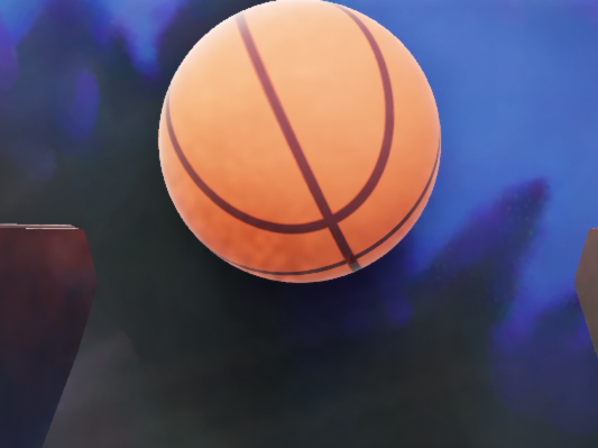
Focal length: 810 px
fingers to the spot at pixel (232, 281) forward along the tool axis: 6 cm
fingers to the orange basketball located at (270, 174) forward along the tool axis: 3 cm
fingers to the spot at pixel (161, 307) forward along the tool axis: 5 cm
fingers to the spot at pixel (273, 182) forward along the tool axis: 3 cm
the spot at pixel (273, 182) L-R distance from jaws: Left by 1 cm
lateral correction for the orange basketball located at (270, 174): Left
